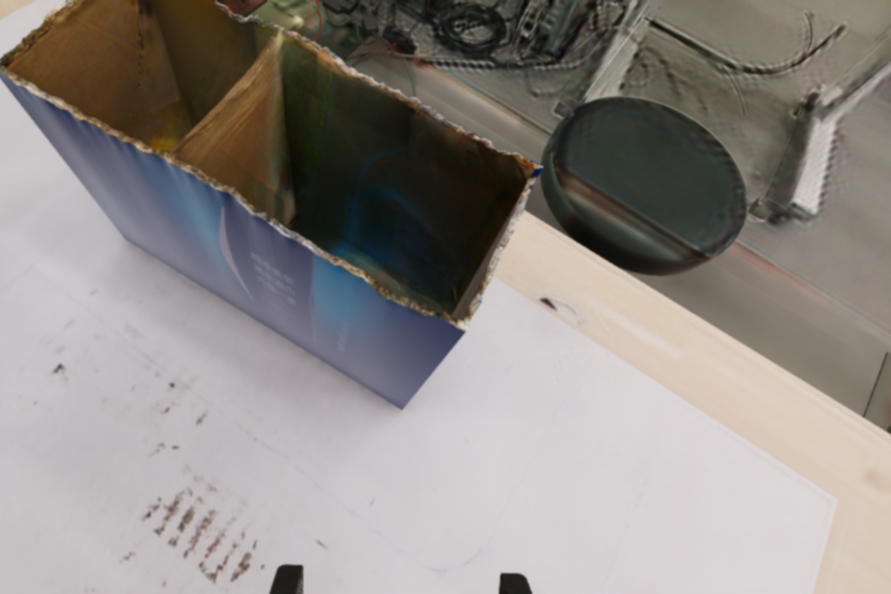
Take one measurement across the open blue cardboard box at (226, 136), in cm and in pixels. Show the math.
True size ≈ 27.3 cm
Endpoints: (42, 23), (482, 294)
Apparent size = √((482 - 42)² + (294 - 23)²) = 517 px
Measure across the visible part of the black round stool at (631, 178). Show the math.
True size ≈ 30.6 cm
Endpoints: (553, 131), (735, 240)
Apparent size = √((735 - 553)² + (240 - 131)²) = 212 px
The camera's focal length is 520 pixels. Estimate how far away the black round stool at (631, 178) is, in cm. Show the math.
Depth = focal length · true size / apparent size = 520 · 30.6 / 212 = 75.1 cm
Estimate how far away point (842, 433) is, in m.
0.398
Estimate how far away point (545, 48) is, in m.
1.463
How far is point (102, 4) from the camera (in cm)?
27.5
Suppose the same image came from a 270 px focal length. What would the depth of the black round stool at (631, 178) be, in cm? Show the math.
Depth = focal length · true size / apparent size = 270 · 30.6 / 212 = 39.0 cm
